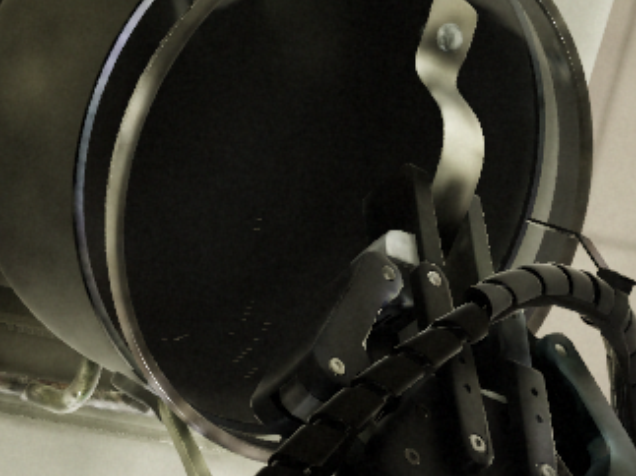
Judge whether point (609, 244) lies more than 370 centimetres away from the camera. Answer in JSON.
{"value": false}
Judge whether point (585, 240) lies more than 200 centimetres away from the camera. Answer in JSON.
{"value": false}
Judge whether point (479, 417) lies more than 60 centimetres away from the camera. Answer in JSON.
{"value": true}
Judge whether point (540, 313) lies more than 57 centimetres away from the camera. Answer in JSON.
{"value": true}
